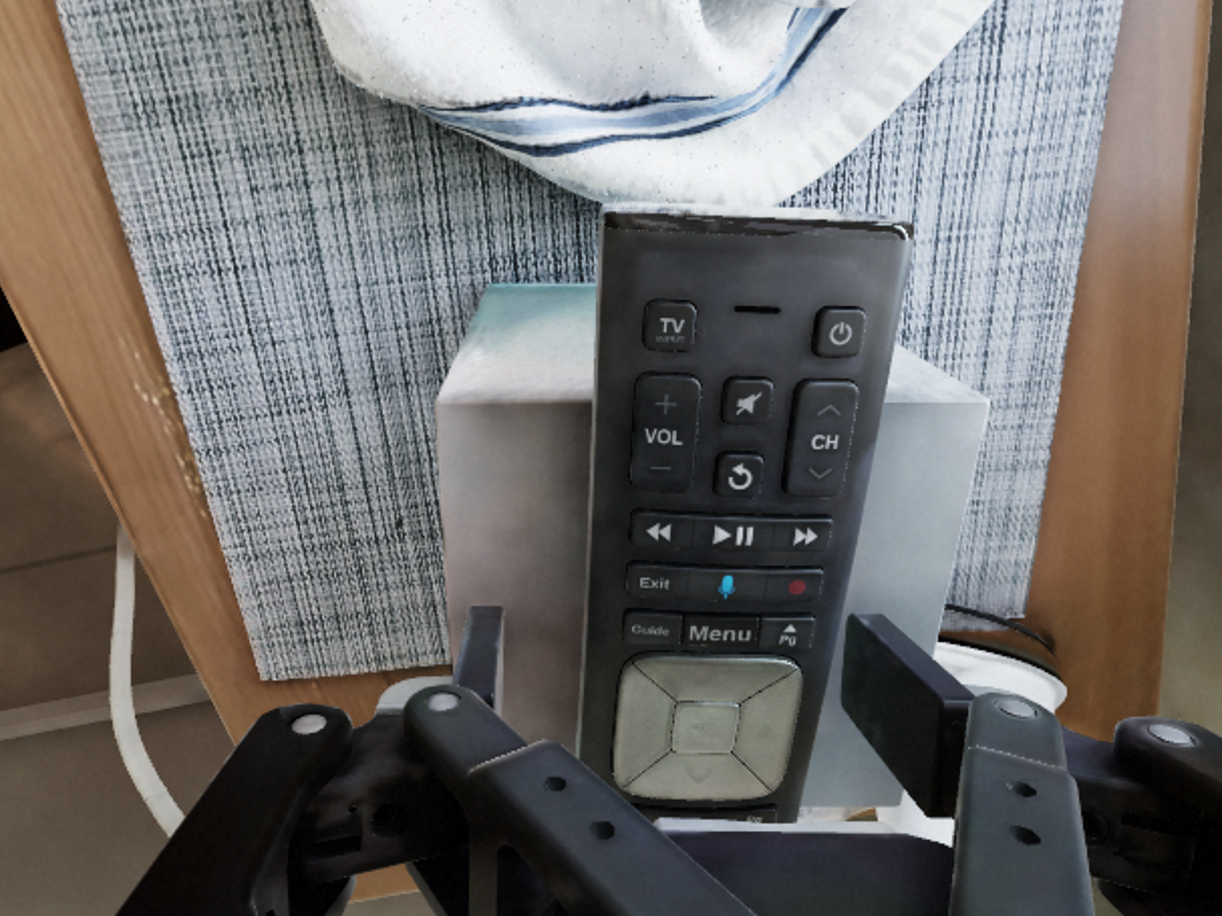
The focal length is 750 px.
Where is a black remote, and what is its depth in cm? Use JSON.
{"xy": [689, 536], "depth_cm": 12.9}
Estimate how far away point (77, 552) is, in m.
1.015
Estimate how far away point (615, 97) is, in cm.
23.2
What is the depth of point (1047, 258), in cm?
26.0
